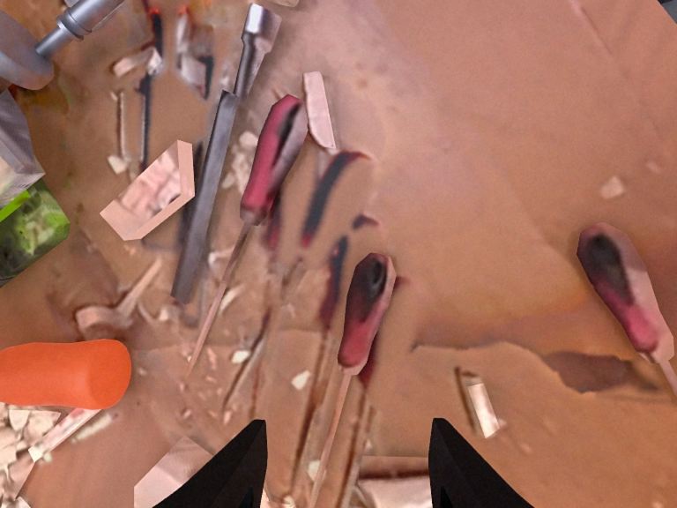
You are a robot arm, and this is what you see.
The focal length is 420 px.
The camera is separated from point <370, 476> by 0.193 m.
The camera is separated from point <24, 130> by 0.189 m.
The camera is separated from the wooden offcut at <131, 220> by 0.202 m.
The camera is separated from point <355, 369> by 0.199 m.
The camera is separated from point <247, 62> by 0.186 m.
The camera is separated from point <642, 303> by 0.169 m.
